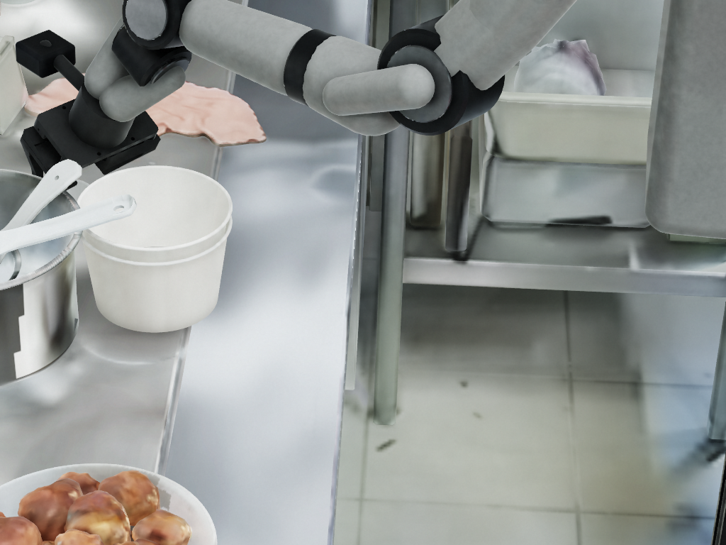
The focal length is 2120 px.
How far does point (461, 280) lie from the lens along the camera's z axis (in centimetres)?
296.8

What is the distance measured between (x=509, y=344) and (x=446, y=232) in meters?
0.40

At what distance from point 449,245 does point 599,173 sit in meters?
0.23

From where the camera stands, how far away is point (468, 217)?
2.93 m

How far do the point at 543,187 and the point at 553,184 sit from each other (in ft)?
0.05

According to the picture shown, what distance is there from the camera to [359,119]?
1745mm

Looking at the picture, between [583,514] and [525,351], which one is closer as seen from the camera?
[583,514]

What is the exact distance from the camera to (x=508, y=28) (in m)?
1.64

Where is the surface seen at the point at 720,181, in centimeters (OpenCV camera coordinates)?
(30.7, -7.8, 182.3)

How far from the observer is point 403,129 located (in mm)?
2830

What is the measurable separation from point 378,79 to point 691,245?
1.39m

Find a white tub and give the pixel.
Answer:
[144, 294]

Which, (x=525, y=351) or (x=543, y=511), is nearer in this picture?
(x=543, y=511)

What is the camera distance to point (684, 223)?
6.074 feet

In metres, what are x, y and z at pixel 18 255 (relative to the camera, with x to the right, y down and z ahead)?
(-0.308, -0.015, 1.896)

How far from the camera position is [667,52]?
177.5 centimetres

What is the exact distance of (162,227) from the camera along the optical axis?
1.99m

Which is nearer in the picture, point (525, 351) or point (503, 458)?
point (503, 458)
